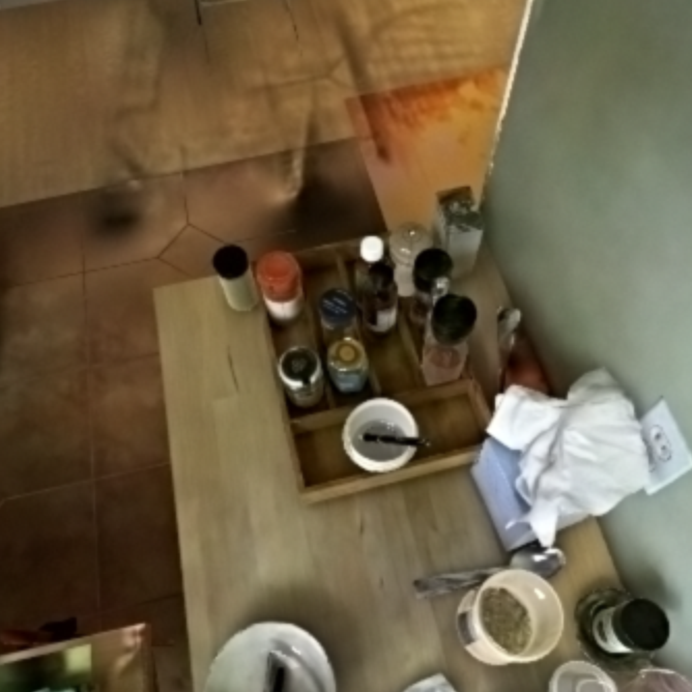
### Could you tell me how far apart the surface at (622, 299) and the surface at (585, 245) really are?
8.3 cm

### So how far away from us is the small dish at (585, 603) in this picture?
73.4 cm

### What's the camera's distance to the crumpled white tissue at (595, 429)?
63.3 cm

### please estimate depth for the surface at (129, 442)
182.4 cm

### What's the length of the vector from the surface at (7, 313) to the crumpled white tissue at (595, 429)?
194.2 cm

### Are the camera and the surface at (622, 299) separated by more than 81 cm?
no

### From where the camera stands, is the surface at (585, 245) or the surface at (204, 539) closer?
the surface at (585, 245)

